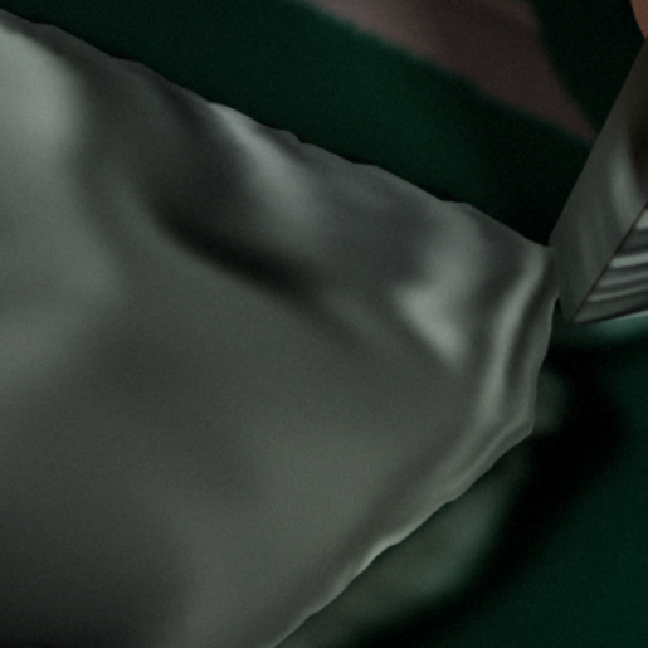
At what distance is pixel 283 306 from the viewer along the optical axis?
30.0cm

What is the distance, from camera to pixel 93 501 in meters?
0.29

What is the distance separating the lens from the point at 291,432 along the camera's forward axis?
11.78 inches

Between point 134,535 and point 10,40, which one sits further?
point 10,40

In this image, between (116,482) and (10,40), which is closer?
(116,482)

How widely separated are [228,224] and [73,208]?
2.7 centimetres

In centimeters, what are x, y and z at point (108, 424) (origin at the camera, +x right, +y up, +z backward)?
(-3.6, -1.7, -29.7)

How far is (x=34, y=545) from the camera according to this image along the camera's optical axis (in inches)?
11.57

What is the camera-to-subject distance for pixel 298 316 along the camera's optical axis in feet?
0.98

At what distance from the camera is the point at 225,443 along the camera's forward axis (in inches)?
11.70

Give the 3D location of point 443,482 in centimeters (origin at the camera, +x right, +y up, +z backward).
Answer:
(2.1, -2.8, -30.7)

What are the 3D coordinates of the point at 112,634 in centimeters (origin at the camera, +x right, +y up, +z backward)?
(-3.6, -5.2, -29.6)

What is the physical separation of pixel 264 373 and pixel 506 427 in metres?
0.04

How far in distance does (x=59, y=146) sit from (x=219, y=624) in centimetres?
8.8

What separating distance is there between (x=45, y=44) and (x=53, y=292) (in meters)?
0.05

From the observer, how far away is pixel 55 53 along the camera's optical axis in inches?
12.41

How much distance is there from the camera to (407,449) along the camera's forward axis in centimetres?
30.0

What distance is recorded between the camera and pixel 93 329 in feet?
0.98

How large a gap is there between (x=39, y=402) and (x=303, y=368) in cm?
4.5

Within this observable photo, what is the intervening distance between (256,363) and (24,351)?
0.130 feet

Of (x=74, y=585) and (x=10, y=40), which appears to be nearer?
(x=74, y=585)
